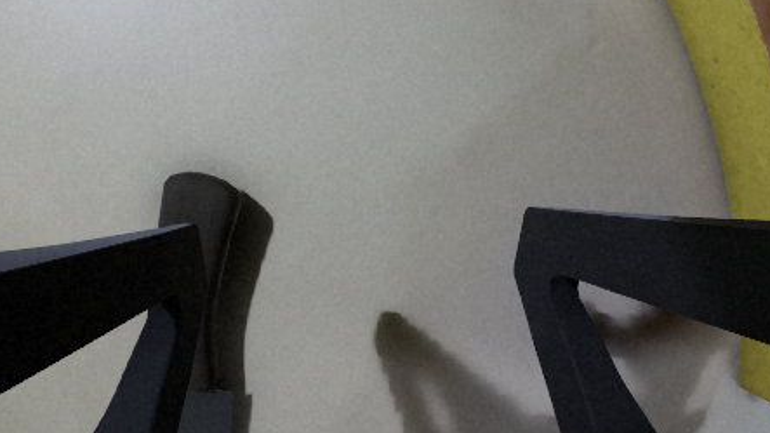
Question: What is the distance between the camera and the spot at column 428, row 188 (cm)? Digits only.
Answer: 13.8

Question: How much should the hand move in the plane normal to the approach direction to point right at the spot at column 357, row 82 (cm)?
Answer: 0.2 right, 2.0 up

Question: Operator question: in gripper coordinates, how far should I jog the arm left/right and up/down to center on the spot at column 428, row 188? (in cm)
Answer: 2.5 right, 1.2 down

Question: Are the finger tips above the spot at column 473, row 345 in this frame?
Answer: yes

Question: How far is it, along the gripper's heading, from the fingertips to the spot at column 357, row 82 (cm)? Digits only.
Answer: 6.9

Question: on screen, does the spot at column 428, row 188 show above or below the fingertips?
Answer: above

